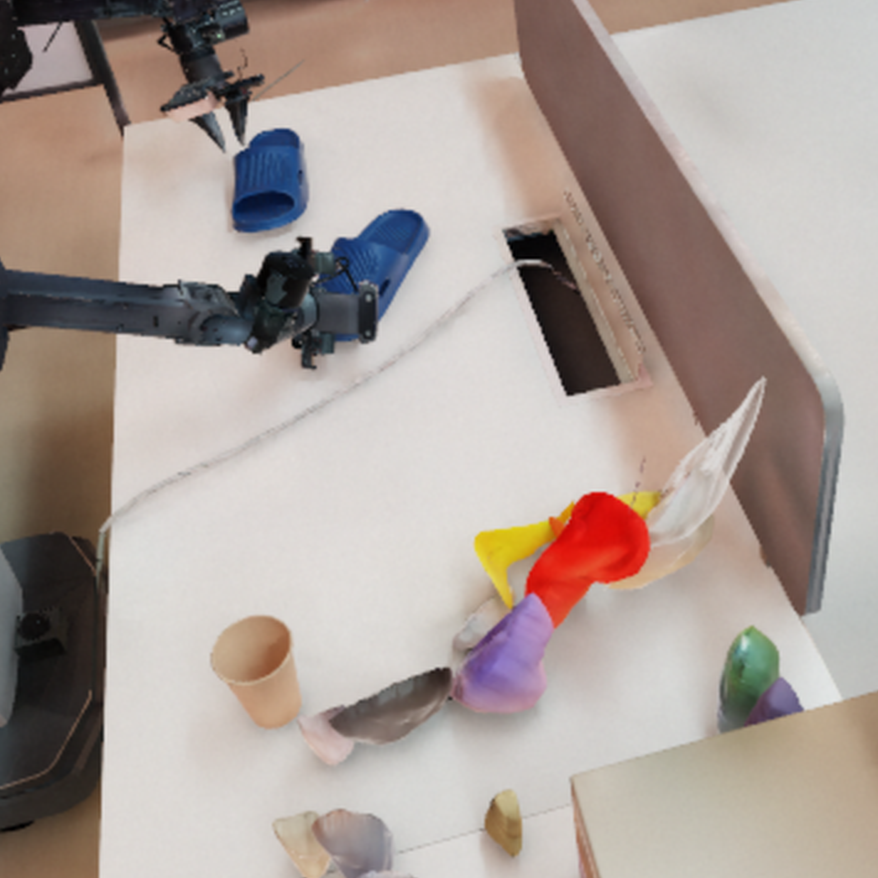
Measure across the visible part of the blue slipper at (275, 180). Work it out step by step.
Real size ≈ 11.2 cm
Edge pixels: (235, 180), (309, 180)
Size in pixels = 309 - 235 = 74 px
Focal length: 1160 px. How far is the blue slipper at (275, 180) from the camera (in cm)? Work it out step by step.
Depth = focal length * real size / size in pixels = 1160 * 11.2 / 74 = 175.6 cm
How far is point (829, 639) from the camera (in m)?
1.167
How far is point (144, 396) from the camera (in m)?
1.505
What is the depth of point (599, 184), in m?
1.604
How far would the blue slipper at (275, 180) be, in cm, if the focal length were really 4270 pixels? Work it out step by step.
Depth = focal length * real size / size in pixels = 4270 * 11.2 / 74 = 646.3 cm
